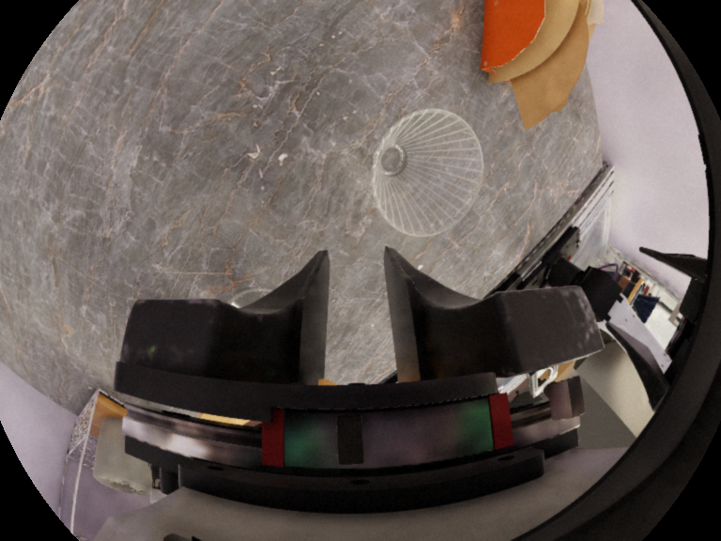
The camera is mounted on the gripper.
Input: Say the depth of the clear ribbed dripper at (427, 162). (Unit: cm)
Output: It's 22.0 cm away.
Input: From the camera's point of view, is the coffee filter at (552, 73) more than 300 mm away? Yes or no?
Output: no
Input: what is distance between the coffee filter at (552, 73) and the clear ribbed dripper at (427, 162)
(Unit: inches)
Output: Roughly 6.2 in in a straight line.
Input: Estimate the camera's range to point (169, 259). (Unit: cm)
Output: It's about 21.5 cm away.
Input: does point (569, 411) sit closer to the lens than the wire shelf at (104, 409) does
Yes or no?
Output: yes
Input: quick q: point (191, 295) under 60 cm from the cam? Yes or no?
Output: yes
